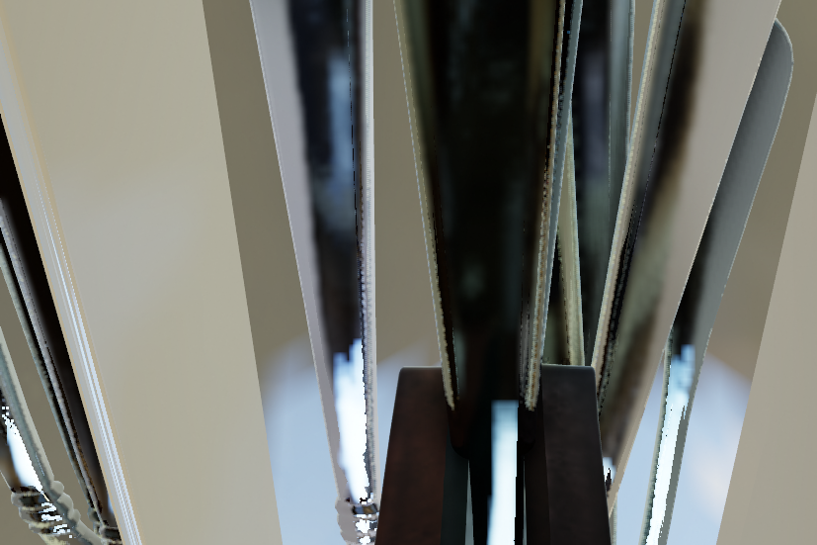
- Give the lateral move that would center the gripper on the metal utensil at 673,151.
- Right by 0.018 m.
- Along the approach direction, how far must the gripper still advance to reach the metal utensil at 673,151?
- About 0.020 m.
